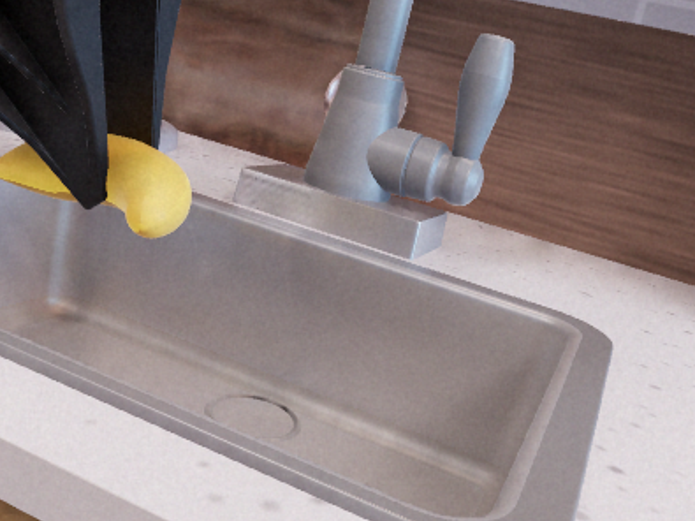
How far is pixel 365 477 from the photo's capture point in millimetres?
286

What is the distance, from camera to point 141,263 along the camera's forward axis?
353mm

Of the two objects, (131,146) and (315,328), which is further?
(315,328)

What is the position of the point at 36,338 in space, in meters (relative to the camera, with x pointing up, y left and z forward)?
(-0.033, 0.133, 0.333)

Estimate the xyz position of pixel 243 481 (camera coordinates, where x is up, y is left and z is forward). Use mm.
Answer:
(-40, 19, 140)

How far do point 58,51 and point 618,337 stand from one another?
0.223 meters

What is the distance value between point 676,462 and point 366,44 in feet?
0.744

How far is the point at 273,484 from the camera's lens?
0.142 meters

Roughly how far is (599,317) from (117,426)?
0.226 meters

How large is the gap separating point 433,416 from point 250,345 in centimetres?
8.5

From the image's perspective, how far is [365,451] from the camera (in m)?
0.305

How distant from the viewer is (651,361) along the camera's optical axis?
0.905 feet

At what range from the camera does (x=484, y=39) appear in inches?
13.05

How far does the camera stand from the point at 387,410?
317mm

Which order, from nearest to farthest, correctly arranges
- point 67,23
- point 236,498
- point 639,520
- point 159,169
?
point 236,498
point 639,520
point 67,23
point 159,169

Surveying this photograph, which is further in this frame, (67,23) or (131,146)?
(131,146)

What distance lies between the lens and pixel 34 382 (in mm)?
157
